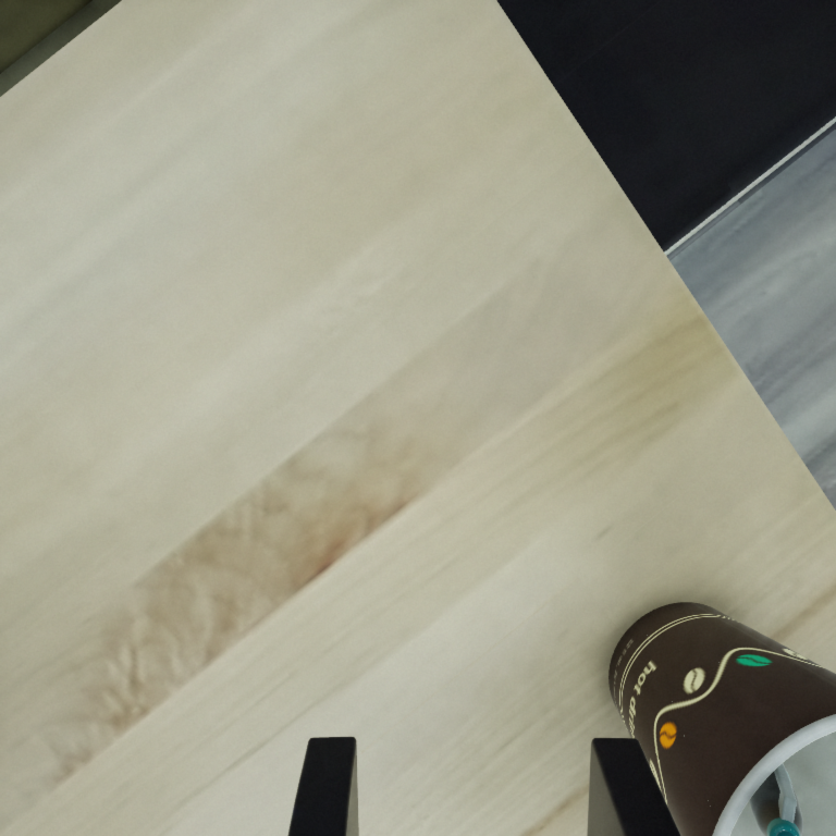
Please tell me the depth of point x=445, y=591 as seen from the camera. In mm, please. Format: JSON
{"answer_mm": 296}

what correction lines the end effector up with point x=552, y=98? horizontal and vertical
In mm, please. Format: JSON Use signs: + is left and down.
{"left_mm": -39, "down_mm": -143}

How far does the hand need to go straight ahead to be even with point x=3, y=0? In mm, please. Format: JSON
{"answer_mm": 253}

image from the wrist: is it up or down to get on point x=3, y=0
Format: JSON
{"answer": "up"}

